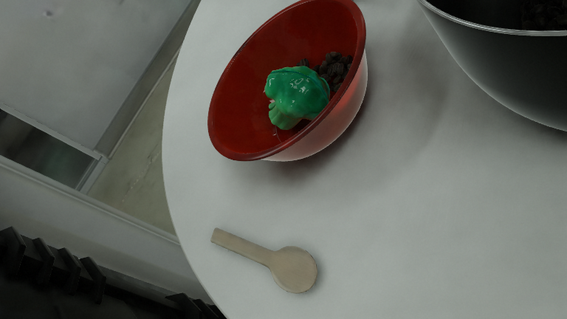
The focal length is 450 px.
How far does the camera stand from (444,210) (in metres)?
0.283

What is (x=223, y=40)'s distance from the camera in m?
0.594

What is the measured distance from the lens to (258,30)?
1.396 feet

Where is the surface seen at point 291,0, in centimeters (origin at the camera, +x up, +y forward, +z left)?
(18.7, 53.0, -1.0)

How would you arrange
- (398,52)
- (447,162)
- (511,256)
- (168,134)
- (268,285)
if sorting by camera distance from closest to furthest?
(511,256)
(447,162)
(268,285)
(398,52)
(168,134)

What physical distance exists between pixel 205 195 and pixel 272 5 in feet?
0.840

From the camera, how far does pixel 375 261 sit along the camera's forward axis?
29.6cm

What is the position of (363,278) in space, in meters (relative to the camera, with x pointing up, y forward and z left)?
(-0.078, 0.296, -0.053)

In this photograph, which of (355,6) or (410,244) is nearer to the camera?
(410,244)

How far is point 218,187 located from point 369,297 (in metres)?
0.206

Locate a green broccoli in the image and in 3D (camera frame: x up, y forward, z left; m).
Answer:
[300,97], at (0.050, 0.360, -0.013)

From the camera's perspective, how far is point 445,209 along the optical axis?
0.283 metres

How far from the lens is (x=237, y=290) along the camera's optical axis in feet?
1.189

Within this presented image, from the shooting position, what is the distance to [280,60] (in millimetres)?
437

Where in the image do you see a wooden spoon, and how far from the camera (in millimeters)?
(300, 267), 330 millimeters

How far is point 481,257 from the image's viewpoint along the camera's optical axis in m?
0.255

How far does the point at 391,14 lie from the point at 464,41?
195 millimetres

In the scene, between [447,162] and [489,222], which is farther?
[447,162]
